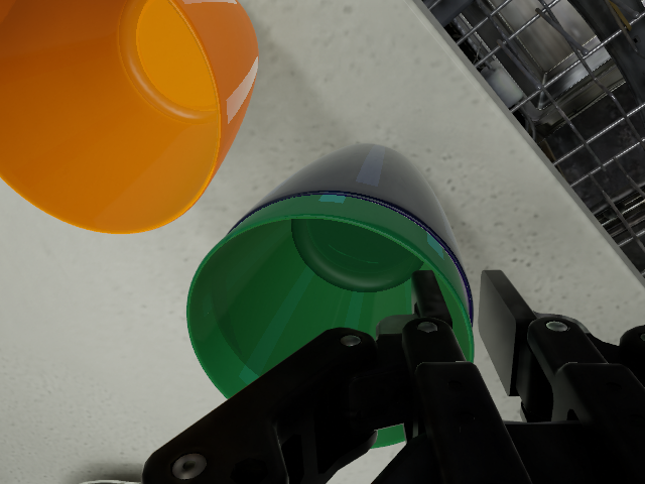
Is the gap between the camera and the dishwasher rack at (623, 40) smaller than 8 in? No
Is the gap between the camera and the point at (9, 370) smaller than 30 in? Yes
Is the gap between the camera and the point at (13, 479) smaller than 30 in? Yes
